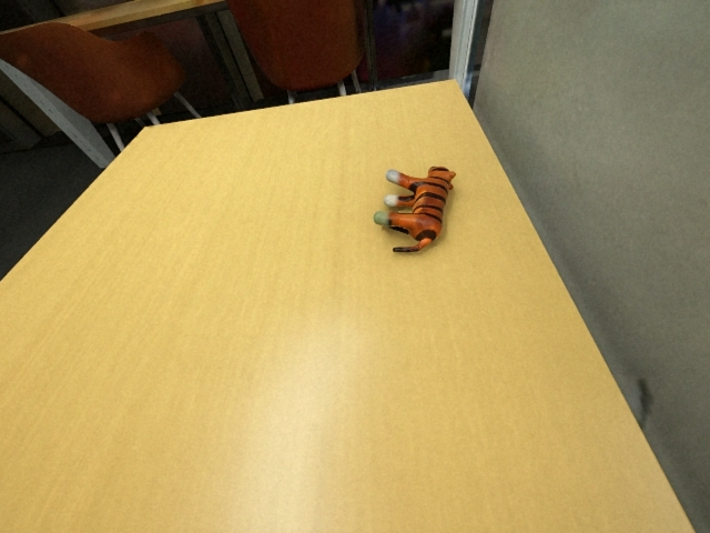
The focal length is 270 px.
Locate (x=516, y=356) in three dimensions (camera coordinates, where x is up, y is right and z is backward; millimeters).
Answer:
(-48, 86, -148)

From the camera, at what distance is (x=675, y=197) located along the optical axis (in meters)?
0.11

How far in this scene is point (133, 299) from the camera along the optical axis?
20.8cm

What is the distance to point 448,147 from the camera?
0.889 ft

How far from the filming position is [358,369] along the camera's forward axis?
155 millimetres

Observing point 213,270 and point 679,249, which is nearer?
point 679,249

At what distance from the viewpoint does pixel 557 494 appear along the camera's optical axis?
0.376 feet

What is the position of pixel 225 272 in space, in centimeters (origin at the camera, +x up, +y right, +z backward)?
(-0.5, -10.1, -21.2)

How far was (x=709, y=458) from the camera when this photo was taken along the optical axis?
0.11 m

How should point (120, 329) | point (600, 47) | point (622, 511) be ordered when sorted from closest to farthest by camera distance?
point (622, 511), point (600, 47), point (120, 329)

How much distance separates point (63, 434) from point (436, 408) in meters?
0.21

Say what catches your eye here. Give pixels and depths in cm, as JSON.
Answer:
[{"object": "small orange toy", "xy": [435, 183], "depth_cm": 20.7}]

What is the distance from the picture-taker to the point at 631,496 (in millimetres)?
112

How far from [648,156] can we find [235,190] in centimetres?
29.5

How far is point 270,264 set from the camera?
0.21m

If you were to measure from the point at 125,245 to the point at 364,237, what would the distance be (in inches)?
8.64

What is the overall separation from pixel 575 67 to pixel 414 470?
0.770 feet

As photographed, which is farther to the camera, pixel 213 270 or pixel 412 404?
pixel 213 270
